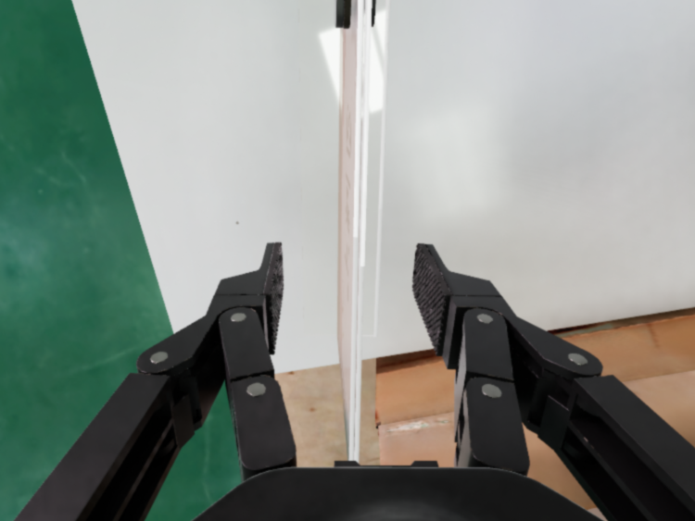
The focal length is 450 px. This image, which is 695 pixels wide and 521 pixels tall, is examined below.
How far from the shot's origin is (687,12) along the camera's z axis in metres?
0.368

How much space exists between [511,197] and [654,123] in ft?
0.423

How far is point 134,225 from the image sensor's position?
120.2 centimetres

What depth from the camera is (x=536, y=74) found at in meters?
0.387

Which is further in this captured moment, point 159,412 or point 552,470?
point 552,470

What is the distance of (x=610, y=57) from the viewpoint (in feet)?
1.247

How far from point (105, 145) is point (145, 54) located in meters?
0.887

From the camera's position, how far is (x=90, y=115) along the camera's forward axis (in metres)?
1.124

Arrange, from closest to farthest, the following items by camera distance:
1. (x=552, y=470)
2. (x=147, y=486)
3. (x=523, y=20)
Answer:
1. (x=147, y=486)
2. (x=552, y=470)
3. (x=523, y=20)

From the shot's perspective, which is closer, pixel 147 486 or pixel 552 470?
pixel 147 486

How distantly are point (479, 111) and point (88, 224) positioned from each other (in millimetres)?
1177

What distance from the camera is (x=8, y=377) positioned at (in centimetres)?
136.5

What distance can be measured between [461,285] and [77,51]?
132.8 cm

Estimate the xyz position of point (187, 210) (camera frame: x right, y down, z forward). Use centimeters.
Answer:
(-16.3, -5.3, 43.9)

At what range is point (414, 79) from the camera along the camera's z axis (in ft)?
1.288

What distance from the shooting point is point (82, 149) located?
3.776 ft

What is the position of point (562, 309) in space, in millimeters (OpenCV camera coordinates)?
(198, 42, 443)

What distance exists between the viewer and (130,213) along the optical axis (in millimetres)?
1193

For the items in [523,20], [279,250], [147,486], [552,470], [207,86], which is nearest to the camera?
[147,486]

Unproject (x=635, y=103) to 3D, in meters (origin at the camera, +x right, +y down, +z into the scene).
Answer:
(0.242, -0.136, 0.389)

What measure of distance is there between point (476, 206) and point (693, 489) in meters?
0.357

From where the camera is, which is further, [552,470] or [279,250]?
[552,470]

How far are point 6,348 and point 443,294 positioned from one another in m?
1.643
